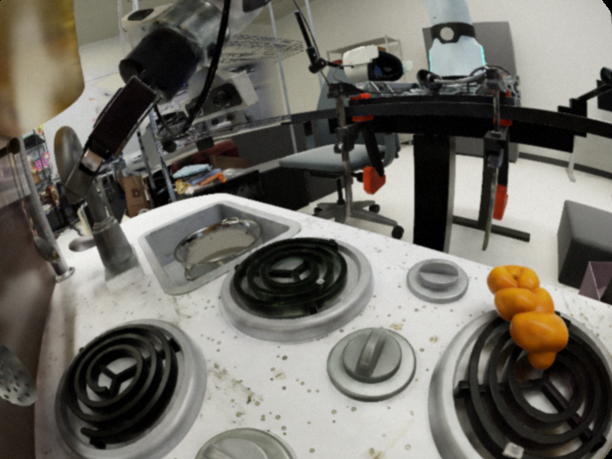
If you measured from the camera, would the white vr headset at <384, 65> or the orange lumpy food at <519, 289> be closer? The orange lumpy food
What's the z-distance of point <175, 266> from the camera? Give it in cm. About 42.0 cm
Distance of the hob knob at <364, 365> from the lens? Give it in cm. About 12.2 cm
What's the spatial distance between point <402, 339> and the white vr headset at <384, 65>? Give it in cm. About 76.1 cm
What depth does the camera see point <384, 211> at? Give it in cm. About 172.9 cm
Pick the nearer of point <97, 213> and point <91, 174>. Point <91, 174>
Please compute the straight-line distance between the hob knob at <364, 365> and the orange lumpy food at <519, 289>. Give it in cm. About 9.9 cm
Which sits closer to the camera, point <92, 155> or point <465, 332>, in this frame? Point <465, 332>
